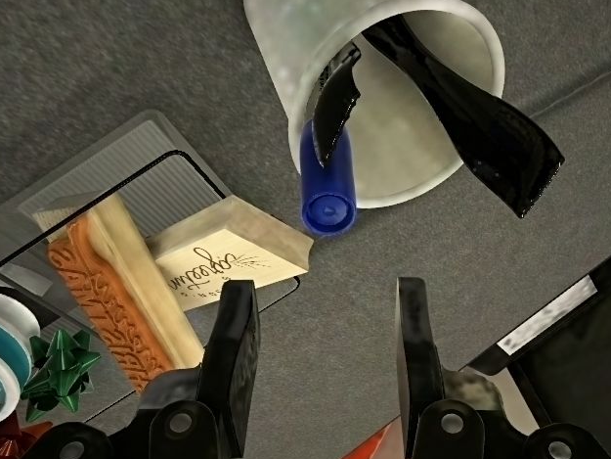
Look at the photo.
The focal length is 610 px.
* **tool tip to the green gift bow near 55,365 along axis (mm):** 117
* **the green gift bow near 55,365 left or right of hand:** left
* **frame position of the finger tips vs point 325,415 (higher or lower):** higher
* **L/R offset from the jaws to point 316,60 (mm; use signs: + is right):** -6
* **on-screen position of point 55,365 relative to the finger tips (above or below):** below
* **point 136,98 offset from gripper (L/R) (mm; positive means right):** -103
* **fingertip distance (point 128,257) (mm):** 176
